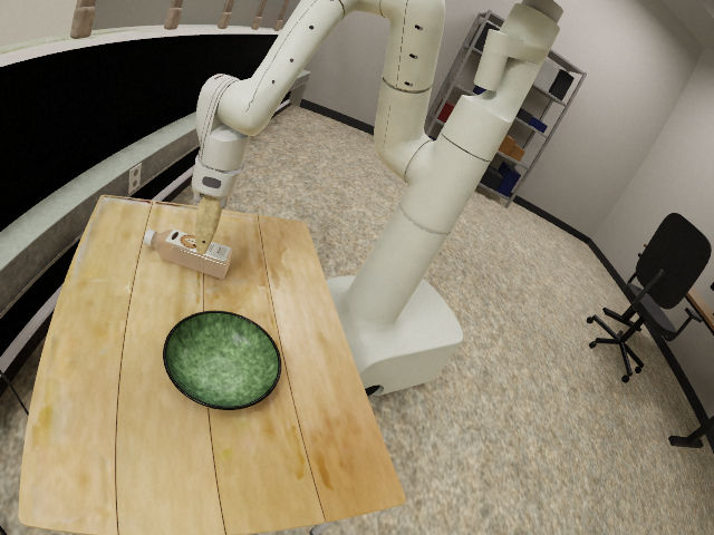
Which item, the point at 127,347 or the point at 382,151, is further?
the point at 382,151

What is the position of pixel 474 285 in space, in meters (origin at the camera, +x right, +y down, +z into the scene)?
(0.720, 0.113, 2.163)

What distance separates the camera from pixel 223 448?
1.601 feet

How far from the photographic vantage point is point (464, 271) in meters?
2.26

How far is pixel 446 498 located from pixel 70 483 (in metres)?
1.06

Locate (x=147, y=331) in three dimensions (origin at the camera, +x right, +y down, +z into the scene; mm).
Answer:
(-380, 116, 585)

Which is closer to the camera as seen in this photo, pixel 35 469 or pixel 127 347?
pixel 35 469

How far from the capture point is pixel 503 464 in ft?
3.90

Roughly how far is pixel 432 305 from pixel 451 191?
600mm

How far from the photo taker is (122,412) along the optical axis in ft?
1.49

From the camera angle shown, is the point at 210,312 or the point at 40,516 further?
the point at 210,312

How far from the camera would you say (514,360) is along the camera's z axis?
1731mm

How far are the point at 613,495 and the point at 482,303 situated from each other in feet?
4.27

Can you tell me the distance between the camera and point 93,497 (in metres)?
0.34

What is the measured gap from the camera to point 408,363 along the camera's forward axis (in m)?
1.14

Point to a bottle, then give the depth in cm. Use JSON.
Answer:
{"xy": [180, 252], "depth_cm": 71.5}

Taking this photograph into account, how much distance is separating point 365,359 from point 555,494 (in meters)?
1.02

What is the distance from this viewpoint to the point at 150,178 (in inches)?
46.01

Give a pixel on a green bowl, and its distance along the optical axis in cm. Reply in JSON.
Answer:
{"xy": [240, 351], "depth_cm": 63.2}
